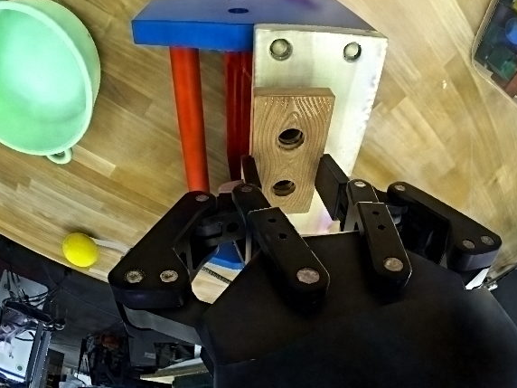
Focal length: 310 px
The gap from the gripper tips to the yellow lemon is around 0.38 metres.
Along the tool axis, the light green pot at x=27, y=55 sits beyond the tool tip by 0.12 metres.
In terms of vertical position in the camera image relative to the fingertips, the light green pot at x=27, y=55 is further up.
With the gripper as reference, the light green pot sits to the left.
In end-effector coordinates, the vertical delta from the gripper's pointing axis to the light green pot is 0.07 metres up.
